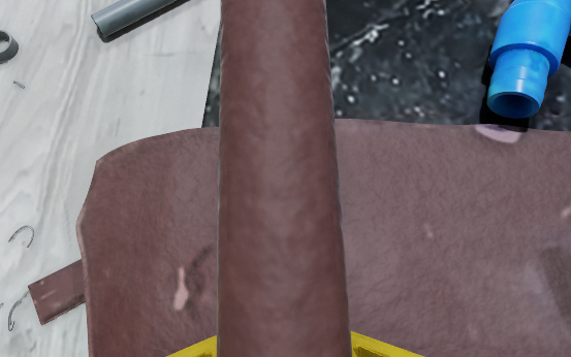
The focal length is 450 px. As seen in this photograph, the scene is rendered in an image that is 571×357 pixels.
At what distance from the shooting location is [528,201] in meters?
0.137

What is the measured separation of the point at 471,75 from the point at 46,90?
46.9cm

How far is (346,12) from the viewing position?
0.556ft

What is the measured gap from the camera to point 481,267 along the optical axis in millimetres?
130

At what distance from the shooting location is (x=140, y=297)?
132 millimetres

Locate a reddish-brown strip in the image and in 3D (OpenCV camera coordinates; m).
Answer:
[45, 299], at (-0.212, 0.108, 0.402)

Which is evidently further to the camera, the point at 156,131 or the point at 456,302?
the point at 156,131

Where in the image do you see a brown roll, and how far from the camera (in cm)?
(275, 142), 8.0 cm

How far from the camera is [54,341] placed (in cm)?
39.1

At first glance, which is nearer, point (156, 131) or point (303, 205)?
point (303, 205)

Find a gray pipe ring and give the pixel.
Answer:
(1, 56)

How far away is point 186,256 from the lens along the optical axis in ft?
0.438

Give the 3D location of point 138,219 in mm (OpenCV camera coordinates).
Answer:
(-47, 13, 146)

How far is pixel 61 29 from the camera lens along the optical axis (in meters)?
0.522

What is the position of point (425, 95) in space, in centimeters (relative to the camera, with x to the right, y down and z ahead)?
(4.8, -2.9, 15.5)

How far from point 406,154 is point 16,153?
17.62 inches

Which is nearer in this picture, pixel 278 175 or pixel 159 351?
pixel 278 175

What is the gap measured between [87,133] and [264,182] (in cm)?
44.2

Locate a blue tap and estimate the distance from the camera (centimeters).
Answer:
(561,0), 14.2 centimeters

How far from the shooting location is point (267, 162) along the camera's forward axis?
7.9 cm

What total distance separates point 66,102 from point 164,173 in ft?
1.304
